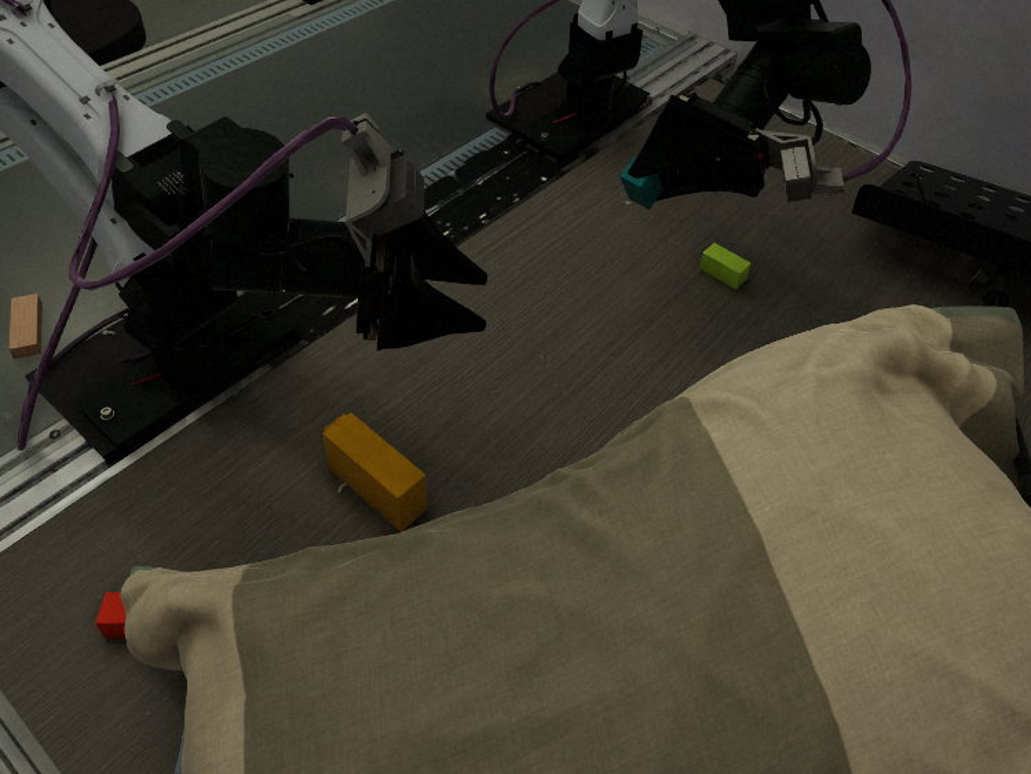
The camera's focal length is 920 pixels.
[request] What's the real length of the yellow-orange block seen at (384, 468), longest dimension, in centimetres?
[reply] 11.2 cm
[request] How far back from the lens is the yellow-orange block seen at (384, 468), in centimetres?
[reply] 77.4 cm
